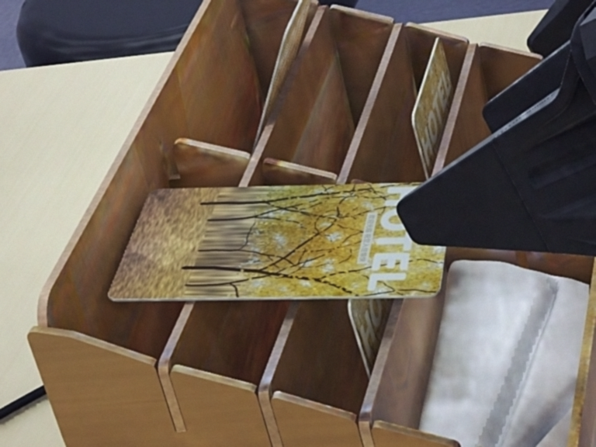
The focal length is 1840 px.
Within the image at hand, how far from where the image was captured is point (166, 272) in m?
0.48

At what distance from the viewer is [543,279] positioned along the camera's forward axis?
0.52 metres

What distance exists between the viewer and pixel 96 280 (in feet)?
1.58

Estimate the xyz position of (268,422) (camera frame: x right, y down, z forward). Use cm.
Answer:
(-0.7, 4.8, 44.8)

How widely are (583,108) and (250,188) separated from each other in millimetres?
146

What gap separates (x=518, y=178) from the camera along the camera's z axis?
0.40 metres

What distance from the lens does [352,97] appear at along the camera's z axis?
0.62m

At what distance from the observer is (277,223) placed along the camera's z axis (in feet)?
1.61

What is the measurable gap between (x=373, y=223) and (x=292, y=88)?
0.293 feet

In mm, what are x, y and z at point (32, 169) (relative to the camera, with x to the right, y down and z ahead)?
(-118, -24, 819)

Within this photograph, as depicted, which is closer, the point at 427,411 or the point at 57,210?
the point at 427,411

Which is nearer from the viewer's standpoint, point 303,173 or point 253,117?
point 303,173

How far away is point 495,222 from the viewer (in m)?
0.41

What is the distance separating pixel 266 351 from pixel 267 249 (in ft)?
0.16

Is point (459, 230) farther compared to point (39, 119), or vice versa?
point (39, 119)

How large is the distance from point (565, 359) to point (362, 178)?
0.08 meters

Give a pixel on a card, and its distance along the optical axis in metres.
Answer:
[374, 253], 0.474 metres

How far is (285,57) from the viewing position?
548mm
